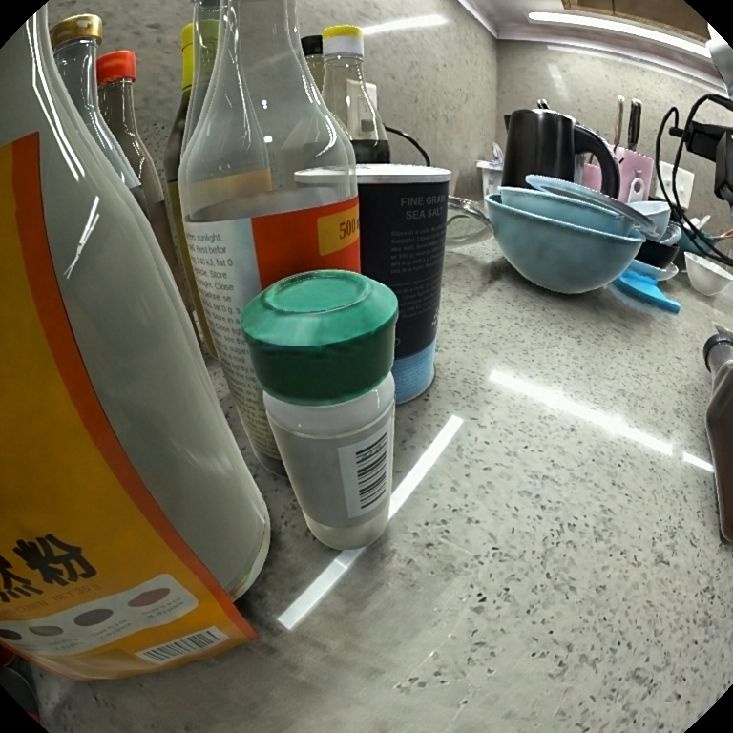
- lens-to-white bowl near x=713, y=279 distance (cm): 36.9
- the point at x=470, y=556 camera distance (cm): 13.1
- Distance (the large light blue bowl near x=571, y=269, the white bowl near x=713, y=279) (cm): 44.7
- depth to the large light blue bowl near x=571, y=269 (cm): 29.9
